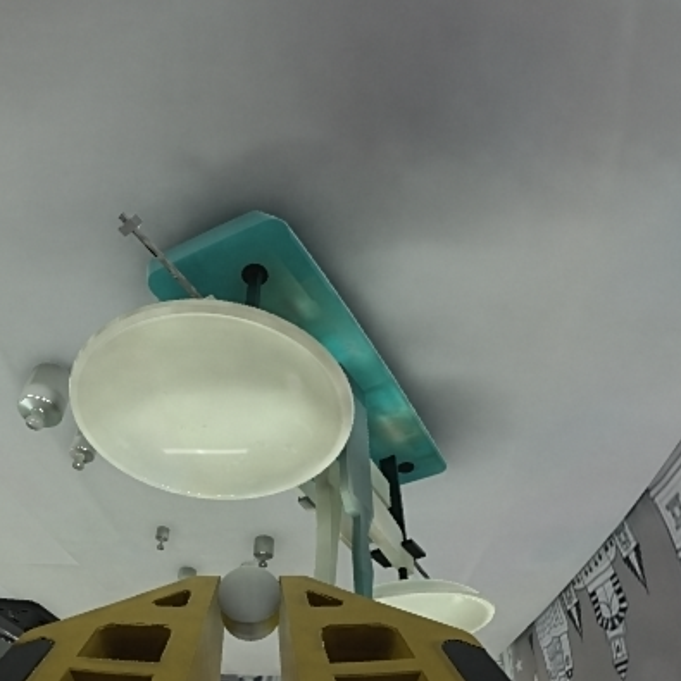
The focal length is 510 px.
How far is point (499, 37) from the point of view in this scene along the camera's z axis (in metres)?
0.140

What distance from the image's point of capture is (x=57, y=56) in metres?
0.130

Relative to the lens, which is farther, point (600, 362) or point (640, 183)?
point (600, 362)

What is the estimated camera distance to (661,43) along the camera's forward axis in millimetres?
136

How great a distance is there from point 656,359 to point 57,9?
28.6cm

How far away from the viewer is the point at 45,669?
0.043 m

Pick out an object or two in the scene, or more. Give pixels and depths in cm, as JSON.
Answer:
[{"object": "silver weight", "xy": [47, 390], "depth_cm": 19.7}]

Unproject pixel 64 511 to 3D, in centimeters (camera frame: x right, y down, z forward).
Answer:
(-18.5, 10.9, 29.2)

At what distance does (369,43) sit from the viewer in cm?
14.1

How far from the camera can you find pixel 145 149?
0.512 ft

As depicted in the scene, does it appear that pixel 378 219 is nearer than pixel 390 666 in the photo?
No

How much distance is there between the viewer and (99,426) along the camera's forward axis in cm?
12.2

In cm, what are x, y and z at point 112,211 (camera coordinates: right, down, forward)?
(-7.9, -5.0, 16.9)

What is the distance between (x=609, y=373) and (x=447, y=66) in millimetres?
166

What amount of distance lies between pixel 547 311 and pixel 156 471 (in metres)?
0.169

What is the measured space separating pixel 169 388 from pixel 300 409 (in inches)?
1.37

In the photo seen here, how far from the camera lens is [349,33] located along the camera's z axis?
139mm

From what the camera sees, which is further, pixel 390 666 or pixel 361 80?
pixel 361 80
